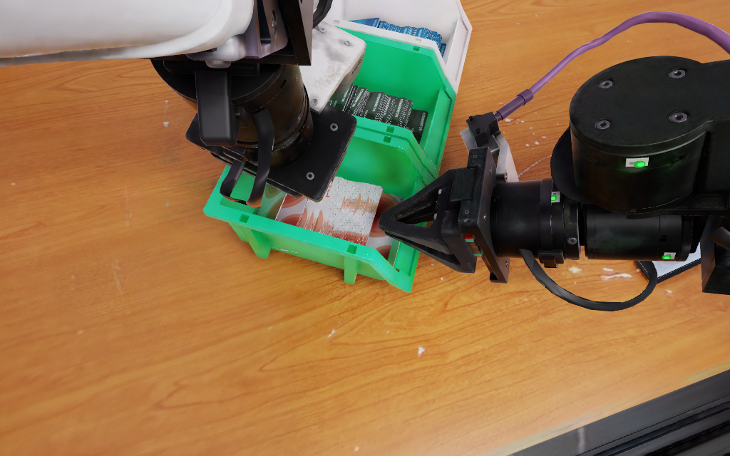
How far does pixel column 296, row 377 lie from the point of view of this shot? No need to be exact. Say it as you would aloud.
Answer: Thirty-two centimetres.
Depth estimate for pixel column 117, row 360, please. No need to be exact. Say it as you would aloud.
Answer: Thirty-two centimetres.
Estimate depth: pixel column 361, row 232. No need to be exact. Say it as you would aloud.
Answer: Thirty-five centimetres.
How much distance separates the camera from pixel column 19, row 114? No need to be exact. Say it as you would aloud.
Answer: Forty-two centimetres.
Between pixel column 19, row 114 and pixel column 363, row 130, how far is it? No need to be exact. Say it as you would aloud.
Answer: Forty centimetres.
